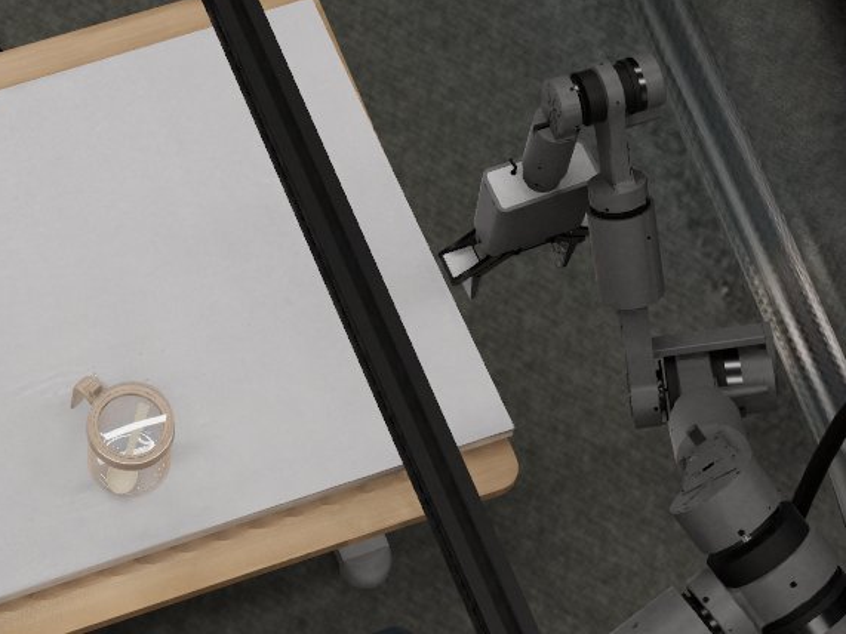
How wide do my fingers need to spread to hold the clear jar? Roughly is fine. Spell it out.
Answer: Nine centimetres
